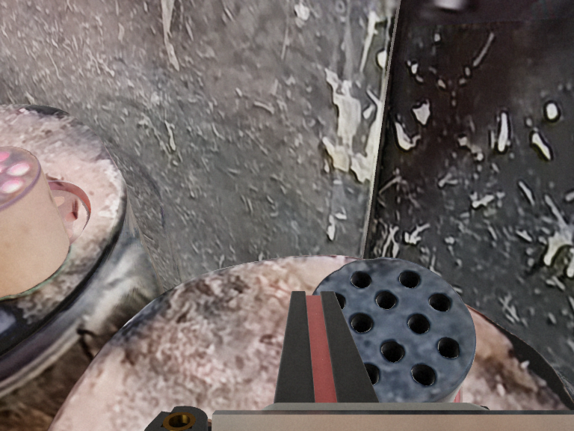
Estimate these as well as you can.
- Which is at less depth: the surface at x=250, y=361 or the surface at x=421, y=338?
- The surface at x=421, y=338.
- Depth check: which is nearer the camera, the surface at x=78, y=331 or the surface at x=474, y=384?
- The surface at x=474, y=384.
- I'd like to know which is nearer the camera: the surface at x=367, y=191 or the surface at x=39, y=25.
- The surface at x=367, y=191.
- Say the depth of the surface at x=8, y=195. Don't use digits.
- Four hundred twenty-two millimetres.
